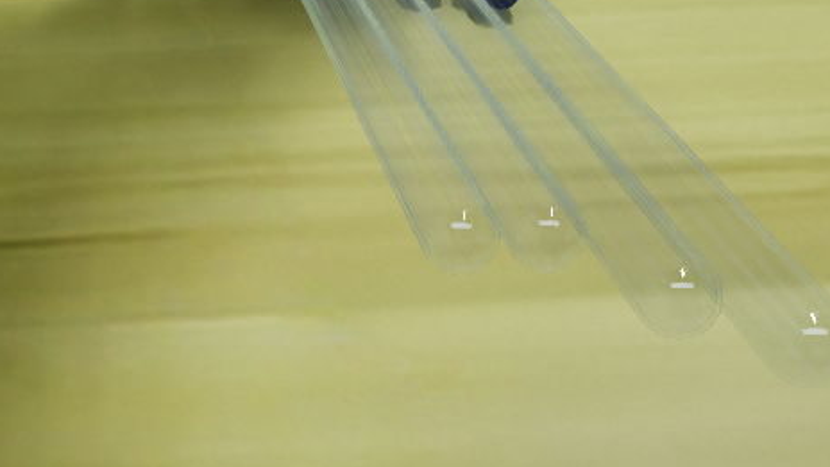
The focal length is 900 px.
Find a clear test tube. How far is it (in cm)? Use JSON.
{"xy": [428, 165], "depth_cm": 17.7}
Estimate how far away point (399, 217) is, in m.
0.19
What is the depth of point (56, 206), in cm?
19.5
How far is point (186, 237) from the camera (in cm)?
18.6
